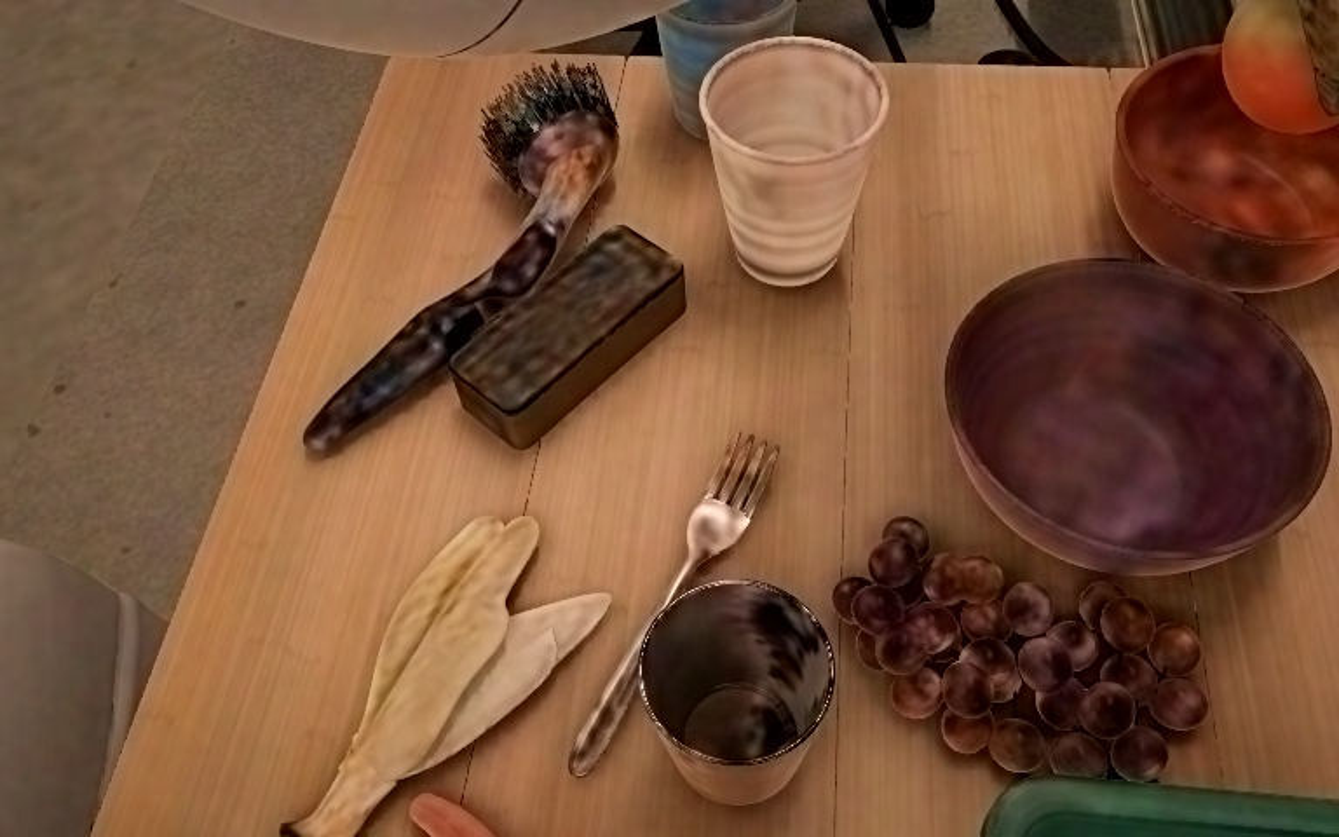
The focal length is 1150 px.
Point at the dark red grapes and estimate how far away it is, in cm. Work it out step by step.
Location: (893, 569)
Edges: (831, 602), (1202, 721)
Apparent size = sqrt((1202 - 831)**2 + (721 - 602)**2) = 390 px
True size ~ 15.1 cm
Depth = focal length * true size / apparent size = 1150 * 15.1 / 390 = 44.5 cm
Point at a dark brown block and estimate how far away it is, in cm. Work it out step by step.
Location: (612, 279)
Edges: (474, 416), (664, 251)
Apparent size = sqrt((664 - 474)**2 + (416 - 251)**2) = 252 px
True size ~ 12.7 cm
Depth = focal length * true size / apparent size = 1150 * 12.7 / 252 = 58.0 cm
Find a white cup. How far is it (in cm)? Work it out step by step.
Location: (794, 213)
Edges: (739, 260), (815, 38)
Apparent size = sqrt((815 - 739)**2 + (260 - 38)**2) = 235 px
True size ~ 11.6 cm
Depth = focal length * true size / apparent size = 1150 * 11.6 / 235 = 56.8 cm
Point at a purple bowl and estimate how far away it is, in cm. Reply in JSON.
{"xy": [1202, 389], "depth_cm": 52.9}
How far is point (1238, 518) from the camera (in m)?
0.487
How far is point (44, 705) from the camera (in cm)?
73.6
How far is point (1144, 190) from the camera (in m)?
0.561
